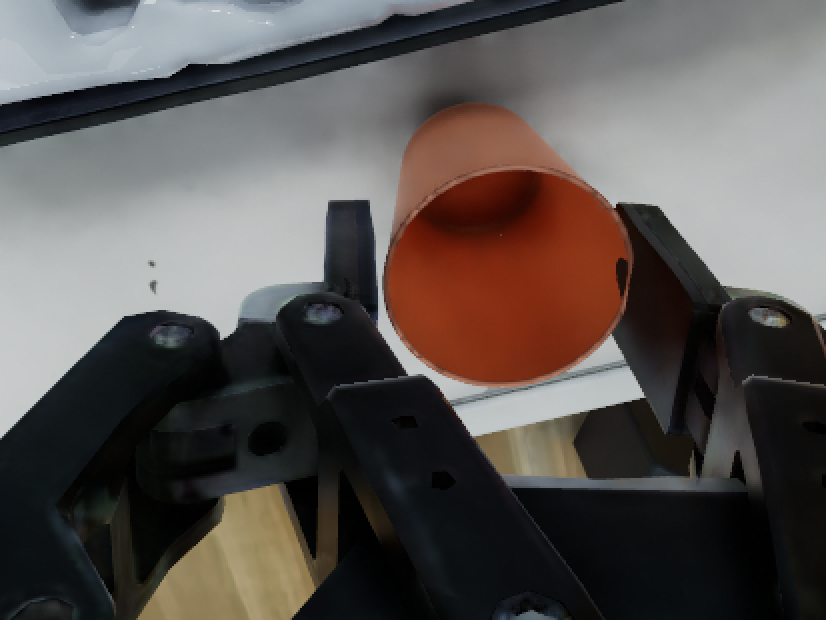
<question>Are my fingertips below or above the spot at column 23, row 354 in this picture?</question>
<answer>Above.</answer>
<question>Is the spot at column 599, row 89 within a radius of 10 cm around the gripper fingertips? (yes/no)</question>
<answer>Yes.</answer>
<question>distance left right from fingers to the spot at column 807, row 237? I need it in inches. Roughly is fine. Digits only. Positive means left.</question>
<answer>-3</answer>
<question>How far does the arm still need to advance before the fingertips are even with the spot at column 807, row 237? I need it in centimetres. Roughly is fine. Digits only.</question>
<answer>4</answer>
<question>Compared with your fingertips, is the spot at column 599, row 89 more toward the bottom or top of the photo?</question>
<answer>Top.</answer>
